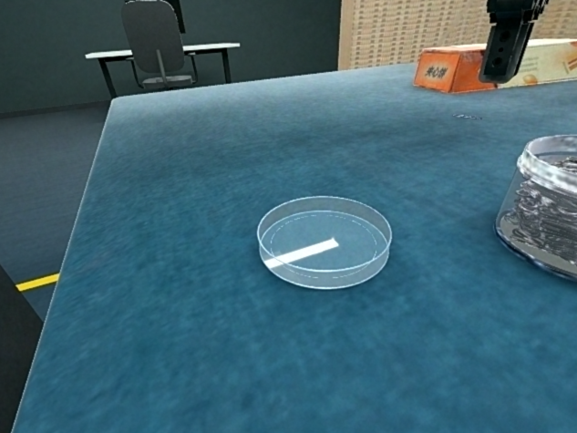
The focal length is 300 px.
Q1. Calculate the distance from pixel (83,327) to the clear round jar lid @ (302,235). Answer in a sentence.
A1. The distance separating pixel (83,327) and the clear round jar lid @ (302,235) is roughly 9.6 centimeters.

Q2. Now determine: pixel (83,327) or the clear round jar lid @ (302,235), which is farther from the camera? Answer in a sentence.
A2. Seen from the camera, of pixel (83,327) and the clear round jar lid @ (302,235) the further one is the clear round jar lid @ (302,235).

Q3. Is it the case that pixel (54,324) lies farther from the camera than pixel (555,372)?
A3. Yes.

Q4. Pixel (38,379) — depth? Answer in a sentence.
A4. Pixel (38,379) is at a depth of 9.0 centimeters.

Q5. What's the depth of pixel (41,265) in this frame? Answer in a sentence.
A5. The camera is separated from pixel (41,265) by 132.4 centimeters.

Q6. Let me know the depth of pixel (388,157). Answer in a sentence.
A6. From where the picture was taken, pixel (388,157) is about 23.4 centimeters away.

